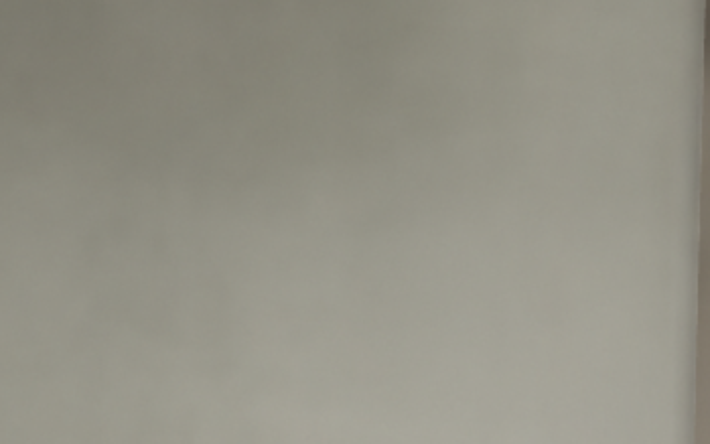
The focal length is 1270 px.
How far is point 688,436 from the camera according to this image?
156 mm

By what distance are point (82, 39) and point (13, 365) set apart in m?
0.044

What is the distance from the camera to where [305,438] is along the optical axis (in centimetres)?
16.3

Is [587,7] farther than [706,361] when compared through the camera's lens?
No

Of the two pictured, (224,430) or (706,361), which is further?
(706,361)

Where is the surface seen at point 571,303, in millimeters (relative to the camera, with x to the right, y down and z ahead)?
(26, 10, 156)

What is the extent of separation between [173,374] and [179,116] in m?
0.034

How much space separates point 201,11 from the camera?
161 mm

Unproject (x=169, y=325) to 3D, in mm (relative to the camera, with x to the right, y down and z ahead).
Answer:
(-24, 13, 165)

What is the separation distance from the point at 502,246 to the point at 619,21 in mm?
30

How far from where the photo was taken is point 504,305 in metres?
0.158

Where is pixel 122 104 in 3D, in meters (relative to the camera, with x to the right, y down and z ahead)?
(-0.030, -0.015, 0.164)

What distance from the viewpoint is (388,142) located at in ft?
0.520

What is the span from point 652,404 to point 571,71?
1.64 inches

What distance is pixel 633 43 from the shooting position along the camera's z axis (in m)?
0.153

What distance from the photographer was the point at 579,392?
0.157m

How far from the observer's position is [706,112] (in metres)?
0.212

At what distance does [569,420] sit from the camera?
158 millimetres
